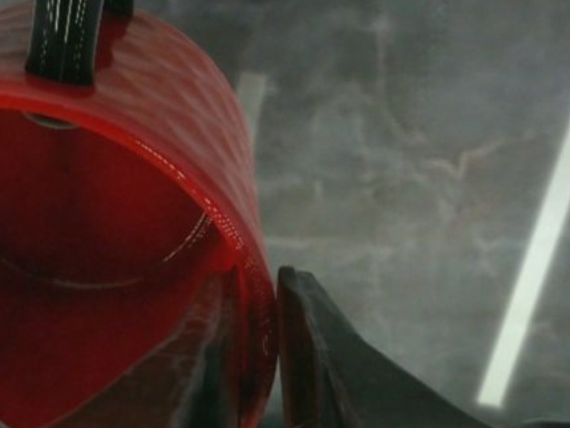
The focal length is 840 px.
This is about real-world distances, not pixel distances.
Q: distance between the spot at column 239, row 91 and the spot at column 311, row 72? Approx. 2.3 cm
I'm trying to tell which is farther from the camera, the spot at column 292, row 375 or the spot at column 311, row 72. The spot at column 311, row 72
Please compute the straight-line distance between the spot at column 392, row 24 and the spot at column 396, row 65. Approx. 1.3 cm
Tell me how far into the scene the spot at column 392, row 24 sits, measured from the camera. Approx. 25.6 cm
Can you measure the spot at column 364, row 231 to the spot at column 364, row 105? Approx. 4.3 cm
Is distance camera to the spot at column 239, row 91 smaller than 44 cm? Yes
In this picture, how far from the camera is the spot at column 396, row 65? Approx. 26.1 cm
